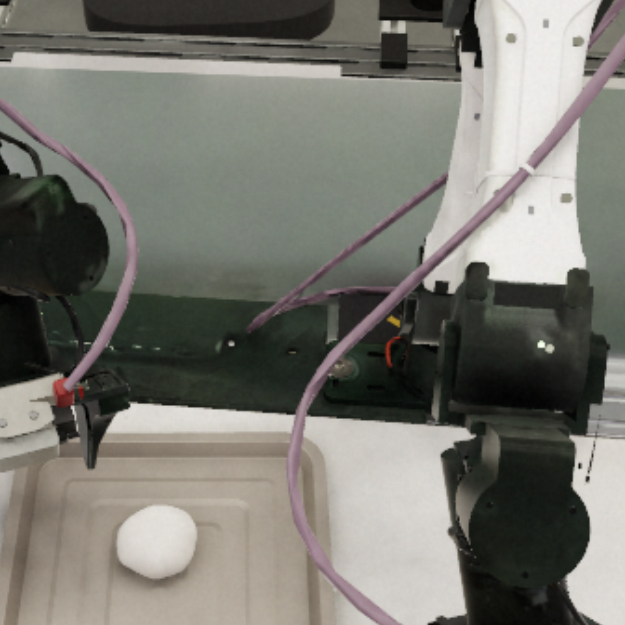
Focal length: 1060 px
Input: Which object has the greater depth, the point at (153,408) or the white dough ball located at (147,532)? Format: JSON
Output: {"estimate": "point at (153,408)"}
Input: How far into the scene is the point at (516,486), counting from the camera in millimetres? Format: JSON
Output: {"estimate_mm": 507}
Input: Would you say the point at (64,573) or the point at (585,512) is farther from the camera? Format: JSON
Output: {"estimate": "point at (64,573)"}
Input: Determine whether the point at (97,190) is located at a distance greater than 2000 mm from the camera. Format: JSON
Output: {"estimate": false}
Input: Find the distance between the point at (581,56) and the camera. (in millimetres) Format: JSON
Output: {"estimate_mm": 601}
Input: Work out how far the point at (181,268) is from the camera's viewpoint. (in millimetres) Format: JSON
Output: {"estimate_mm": 1051}
Input: The white dough ball located at (147,532) from the point at (97,190), distance in millimetres? Format: JSON
Output: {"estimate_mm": 468}
Input: Roughly how far is the point at (153,408) from the point at (181,268) in the actual scene in millimetres? Format: JSON
Output: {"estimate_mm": 179}
